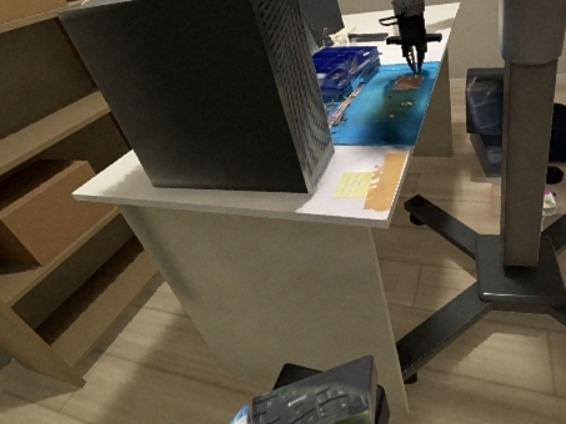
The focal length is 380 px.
Q: Camera-to-black keyboard at 339,403 range?
A: About 25.1 in
Q: For the log: distance between the blue mat at 369,106 and the spot at pixel 362,92?
A: About 3.6 in
Q: depth check: the spot at pixel 151,137 vs the blue mat at 369,106, which is farther
A: The blue mat at 369,106
